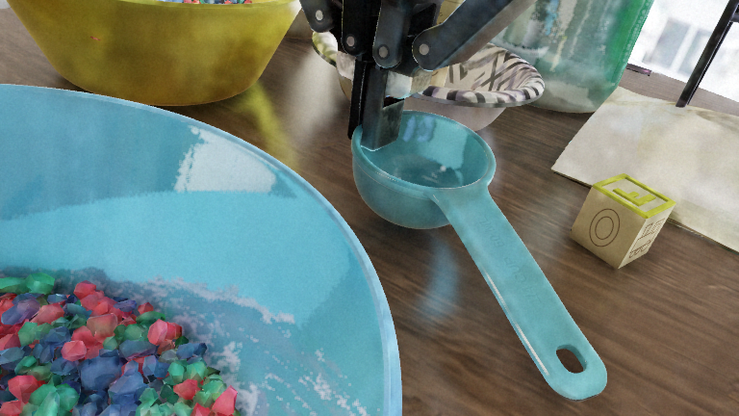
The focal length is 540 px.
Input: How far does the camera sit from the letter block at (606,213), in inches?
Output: 9.7 inches
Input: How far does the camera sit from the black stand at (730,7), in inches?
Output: 13.5 inches
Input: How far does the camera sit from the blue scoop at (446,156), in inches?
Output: 10.2 inches
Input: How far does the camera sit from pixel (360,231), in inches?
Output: 9.4 inches
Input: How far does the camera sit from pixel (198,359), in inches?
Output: 5.7 inches
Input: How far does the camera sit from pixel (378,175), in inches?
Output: 8.2 inches
